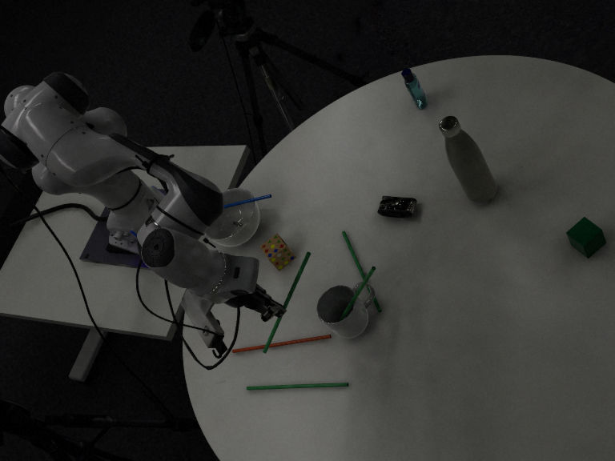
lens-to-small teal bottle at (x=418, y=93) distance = 7 feet.
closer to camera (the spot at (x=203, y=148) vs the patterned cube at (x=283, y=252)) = The patterned cube at (x=283, y=252).
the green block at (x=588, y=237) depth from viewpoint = 5 feet.
